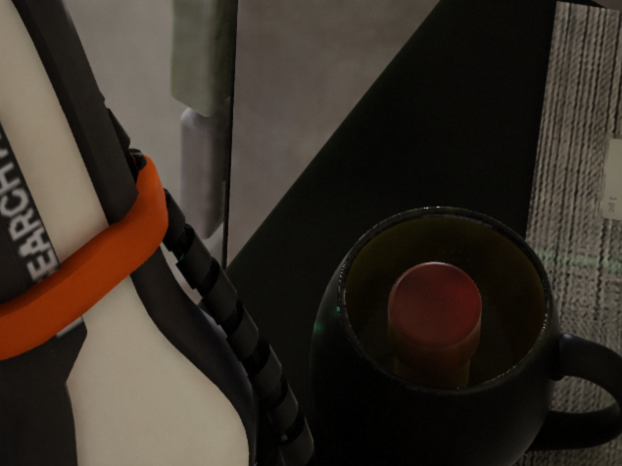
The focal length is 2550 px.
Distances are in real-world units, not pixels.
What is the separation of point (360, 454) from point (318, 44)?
0.65 m

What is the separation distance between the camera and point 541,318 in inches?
42.82

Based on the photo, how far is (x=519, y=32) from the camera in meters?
1.25

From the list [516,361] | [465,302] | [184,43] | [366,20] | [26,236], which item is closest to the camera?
[26,236]

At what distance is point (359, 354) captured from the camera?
3.364ft

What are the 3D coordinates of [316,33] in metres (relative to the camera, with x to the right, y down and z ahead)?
(0.004, -0.130, 1.669)

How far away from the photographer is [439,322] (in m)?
1.01

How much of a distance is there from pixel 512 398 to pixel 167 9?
3.871 ft

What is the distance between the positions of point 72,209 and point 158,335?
0.05 m

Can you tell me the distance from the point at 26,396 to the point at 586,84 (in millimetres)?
609

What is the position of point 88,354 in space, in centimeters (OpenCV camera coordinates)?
(-5.9, 3.2, 67.8)

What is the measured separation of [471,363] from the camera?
44.77 inches

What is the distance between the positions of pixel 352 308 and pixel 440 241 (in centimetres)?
5.2

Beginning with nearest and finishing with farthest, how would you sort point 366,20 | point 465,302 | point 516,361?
point 465,302 → point 516,361 → point 366,20

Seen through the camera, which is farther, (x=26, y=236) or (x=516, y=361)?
(x=516, y=361)

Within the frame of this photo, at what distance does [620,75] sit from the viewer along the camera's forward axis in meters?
1.24

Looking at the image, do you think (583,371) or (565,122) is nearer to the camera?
(583,371)

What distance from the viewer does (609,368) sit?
1.05 meters

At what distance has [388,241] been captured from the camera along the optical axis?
3.551 feet

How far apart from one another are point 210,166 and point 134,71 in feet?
0.83

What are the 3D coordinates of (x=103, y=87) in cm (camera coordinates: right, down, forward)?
(-17.2, -12.1, 212.0)

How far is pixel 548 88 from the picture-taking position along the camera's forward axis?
4.033 ft

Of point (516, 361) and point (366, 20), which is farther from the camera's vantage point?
point (366, 20)
